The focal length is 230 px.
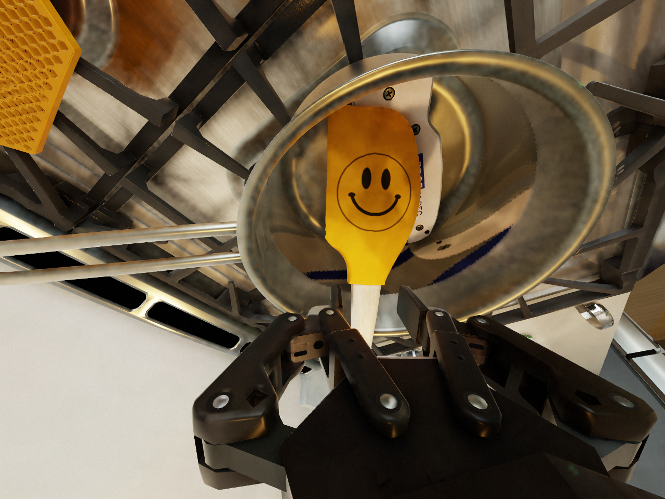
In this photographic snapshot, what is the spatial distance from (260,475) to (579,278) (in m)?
0.515

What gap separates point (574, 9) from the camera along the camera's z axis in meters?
0.186

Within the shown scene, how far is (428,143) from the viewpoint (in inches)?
6.26

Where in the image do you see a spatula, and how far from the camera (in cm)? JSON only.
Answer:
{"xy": [380, 208], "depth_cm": 14.8}

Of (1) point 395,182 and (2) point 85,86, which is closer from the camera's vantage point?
(1) point 395,182

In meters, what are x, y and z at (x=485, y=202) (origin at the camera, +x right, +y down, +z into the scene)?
(0.118, -0.036, 0.178)

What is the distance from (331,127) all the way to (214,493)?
0.483 metres

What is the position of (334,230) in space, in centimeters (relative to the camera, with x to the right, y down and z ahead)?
(0.1, -1.2, 15.2)

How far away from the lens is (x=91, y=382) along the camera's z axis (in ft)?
0.885

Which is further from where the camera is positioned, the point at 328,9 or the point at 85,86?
the point at 85,86

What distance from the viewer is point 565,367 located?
0.085 m

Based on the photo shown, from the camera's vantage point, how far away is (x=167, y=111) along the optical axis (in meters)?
0.172

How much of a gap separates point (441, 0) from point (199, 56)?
8.11 inches

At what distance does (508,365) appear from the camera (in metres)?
0.107

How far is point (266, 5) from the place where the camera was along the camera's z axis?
0.150m

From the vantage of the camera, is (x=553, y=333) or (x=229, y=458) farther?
(x=553, y=333)

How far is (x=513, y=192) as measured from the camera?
0.150 meters

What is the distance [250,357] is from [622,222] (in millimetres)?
450
